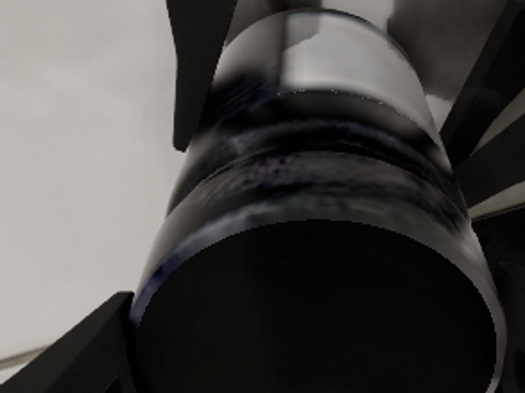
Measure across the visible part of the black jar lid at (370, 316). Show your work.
Physical size ≈ 6.1 cm
Edge pixels: (127, 316), (505, 316)
Apparent size = 505 − 127 = 378 px
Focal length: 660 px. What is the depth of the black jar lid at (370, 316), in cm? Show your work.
Distance = focal length × physical size ÷ apparent size = 660 × 6.1 ÷ 378 = 10.7 cm
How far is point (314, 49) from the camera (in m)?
0.150
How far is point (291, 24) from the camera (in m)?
0.166
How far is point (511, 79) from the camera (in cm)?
16.9
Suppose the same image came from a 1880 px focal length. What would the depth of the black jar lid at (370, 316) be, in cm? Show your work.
Distance = focal length × physical size ÷ apparent size = 1880 × 6.1 ÷ 378 = 30.3 cm
